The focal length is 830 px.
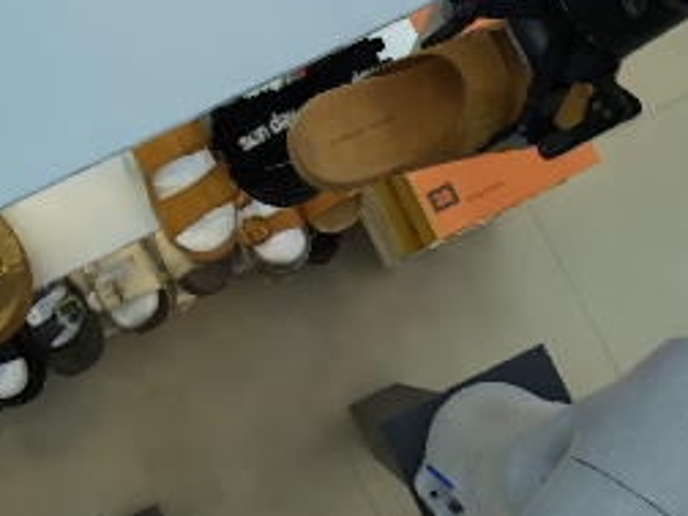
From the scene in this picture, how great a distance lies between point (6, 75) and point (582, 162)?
0.97 m

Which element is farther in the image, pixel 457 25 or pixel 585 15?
pixel 457 25

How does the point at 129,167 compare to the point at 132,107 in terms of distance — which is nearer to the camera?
the point at 132,107

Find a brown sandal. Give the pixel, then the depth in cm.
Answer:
[151,159], 84.5 cm

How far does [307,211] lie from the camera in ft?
3.98

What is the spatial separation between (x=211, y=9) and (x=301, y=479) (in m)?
1.31

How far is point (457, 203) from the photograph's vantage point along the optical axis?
130.4cm

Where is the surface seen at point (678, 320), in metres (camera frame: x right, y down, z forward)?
(0.705, 0.134, 1.871)

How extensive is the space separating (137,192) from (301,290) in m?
0.90

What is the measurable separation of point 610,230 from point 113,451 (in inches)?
46.05

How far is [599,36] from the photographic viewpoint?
47.2cm

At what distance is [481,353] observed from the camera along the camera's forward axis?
181.7cm

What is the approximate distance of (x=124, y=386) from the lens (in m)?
1.73

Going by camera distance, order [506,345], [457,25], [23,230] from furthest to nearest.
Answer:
[506,345]
[23,230]
[457,25]

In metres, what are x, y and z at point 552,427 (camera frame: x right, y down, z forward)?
(0.156, 0.129, 0.655)

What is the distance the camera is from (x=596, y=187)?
1.89 m

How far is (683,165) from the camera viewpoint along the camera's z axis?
1913 millimetres

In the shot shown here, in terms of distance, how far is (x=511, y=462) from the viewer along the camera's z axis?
68.5cm
